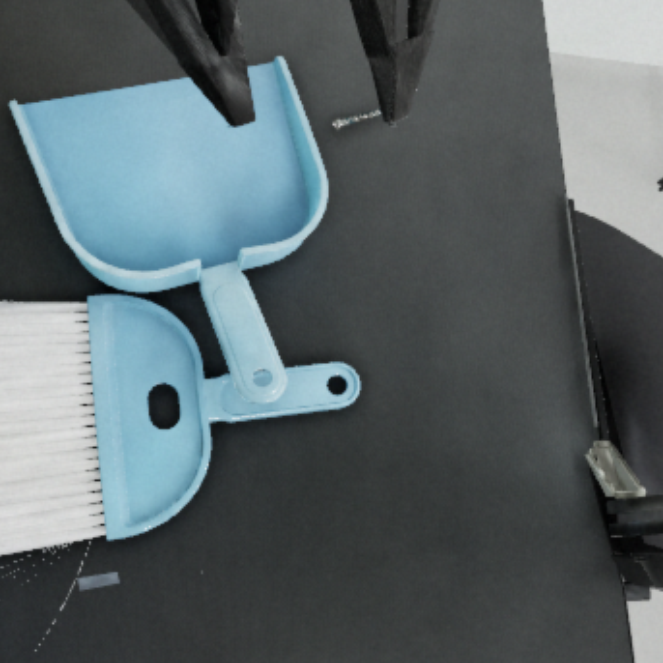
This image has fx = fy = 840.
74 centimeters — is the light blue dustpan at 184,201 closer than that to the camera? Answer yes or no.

yes

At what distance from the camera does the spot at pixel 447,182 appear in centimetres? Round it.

The depth at the spot at pixel 447,182 is 52 centimeters.

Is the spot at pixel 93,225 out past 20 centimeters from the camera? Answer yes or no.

yes

